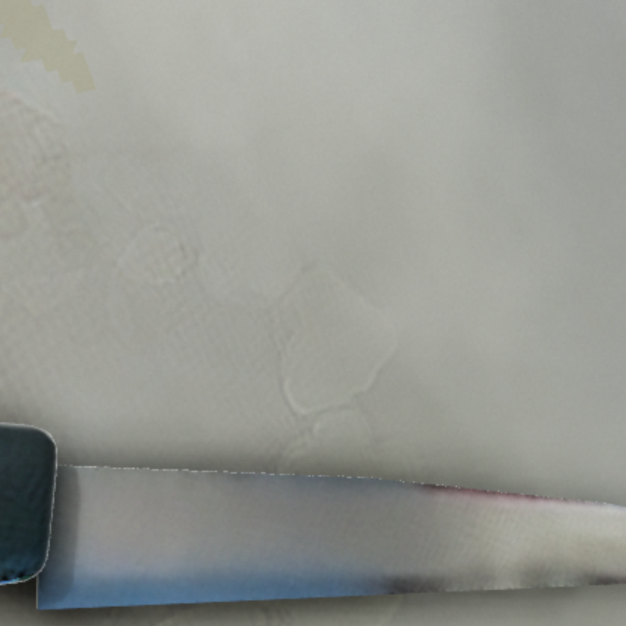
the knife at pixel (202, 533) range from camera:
9.9 in.
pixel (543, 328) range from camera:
14.2 in.
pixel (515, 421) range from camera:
13.5 in.
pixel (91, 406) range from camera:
10.2 in.
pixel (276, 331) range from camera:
11.6 in.
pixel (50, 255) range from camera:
10.2 in.
